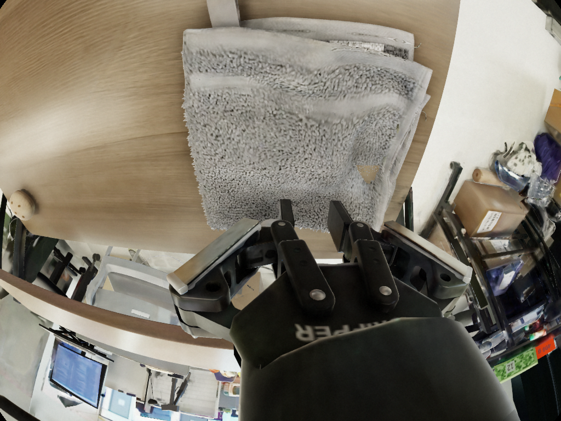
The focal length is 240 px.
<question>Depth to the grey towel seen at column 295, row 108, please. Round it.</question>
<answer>15 centimetres.</answer>
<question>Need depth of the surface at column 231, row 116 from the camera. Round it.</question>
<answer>15 centimetres.</answer>
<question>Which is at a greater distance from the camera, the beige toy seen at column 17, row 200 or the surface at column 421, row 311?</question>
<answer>The beige toy seen at column 17, row 200.</answer>
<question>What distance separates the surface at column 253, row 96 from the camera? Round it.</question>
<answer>14 centimetres.</answer>
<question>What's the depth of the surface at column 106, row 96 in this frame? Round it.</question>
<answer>15 centimetres.</answer>
